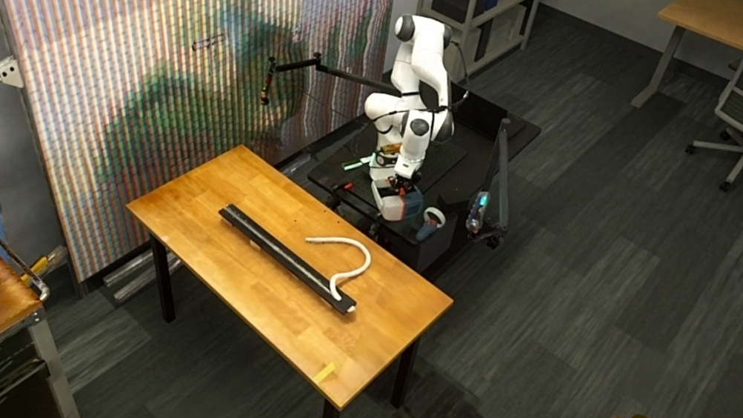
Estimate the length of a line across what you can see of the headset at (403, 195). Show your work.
True span ≈ 17.8 cm
Edge pixels: (376, 202), (420, 191)
Span in pixels = √((420 - 376)² + (202 - 191)²) = 45 px
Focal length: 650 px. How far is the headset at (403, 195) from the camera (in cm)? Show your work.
Depth = focal length · true span / span in pixels = 650 · 17.8 / 45 = 257.1 cm
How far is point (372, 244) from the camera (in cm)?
255.9
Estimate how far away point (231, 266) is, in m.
2.423
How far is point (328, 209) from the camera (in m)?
2.694
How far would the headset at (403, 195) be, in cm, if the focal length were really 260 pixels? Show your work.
Depth = focal length · true span / span in pixels = 260 · 17.8 / 45 = 102.8 cm
